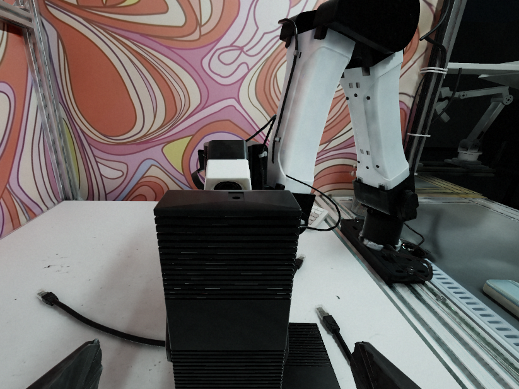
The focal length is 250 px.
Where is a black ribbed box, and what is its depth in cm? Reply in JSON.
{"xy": [219, 234], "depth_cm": 11.4}
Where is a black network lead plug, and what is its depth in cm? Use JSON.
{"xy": [321, 310], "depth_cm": 33.5}
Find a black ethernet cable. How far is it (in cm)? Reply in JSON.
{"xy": [135, 338], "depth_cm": 29.0}
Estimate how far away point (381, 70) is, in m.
0.30
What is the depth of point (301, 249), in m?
0.49
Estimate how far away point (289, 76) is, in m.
0.29
